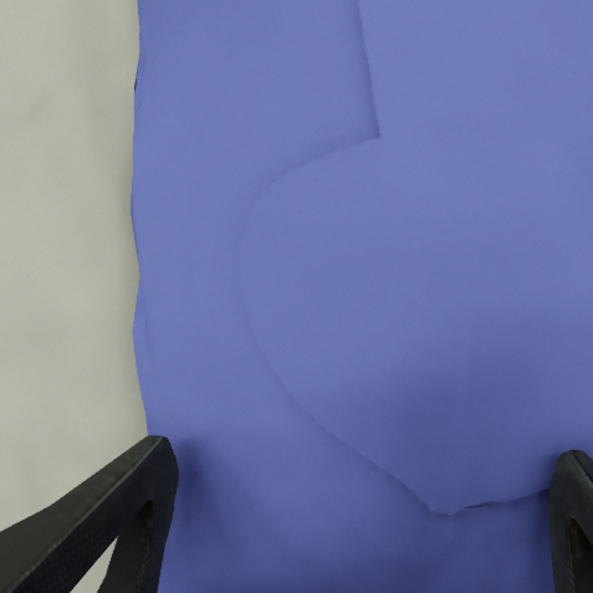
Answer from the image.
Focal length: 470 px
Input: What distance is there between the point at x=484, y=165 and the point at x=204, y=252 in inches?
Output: 2.7
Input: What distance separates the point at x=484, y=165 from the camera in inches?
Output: 4.0
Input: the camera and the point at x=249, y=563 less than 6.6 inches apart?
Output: yes
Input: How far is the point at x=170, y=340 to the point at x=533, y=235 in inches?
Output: 3.6
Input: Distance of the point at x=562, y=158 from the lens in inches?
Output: 3.8
